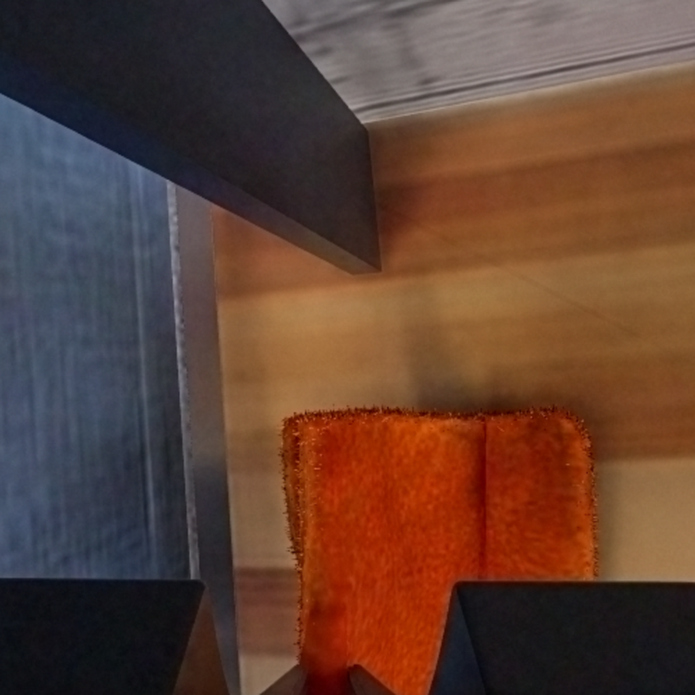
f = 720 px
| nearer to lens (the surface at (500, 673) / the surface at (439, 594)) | The surface at (500, 673). |
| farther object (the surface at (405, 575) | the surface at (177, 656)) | The surface at (405, 575). |
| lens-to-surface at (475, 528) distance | 20.3 cm. |
